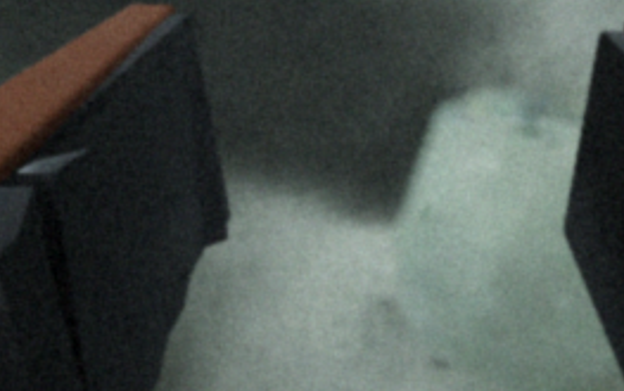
**what is distance of the point at column 416, row 143 to the camera
I need it in centimetres. Reply in plain English.**
Around 91.4 cm.

**Camera-to-point at column 402, row 366 range in centimetres? Reply in plain English.**
Looks like 104.6 cm.

**Which sits in front relative to the camera, the point at column 411, row 162 or the point at column 217, row 219? Reply in plain English.**
The point at column 217, row 219 is the nearer one.

**How far is the point at column 397, row 48 away from the point at column 404, row 197 in centimetres? Reply in plain English.**
About 23.5 cm apart.

**what depth is the point at column 580, row 67 at
I need it in centimetres. Reply in plain English.**
Somewhere near 84.4 cm.

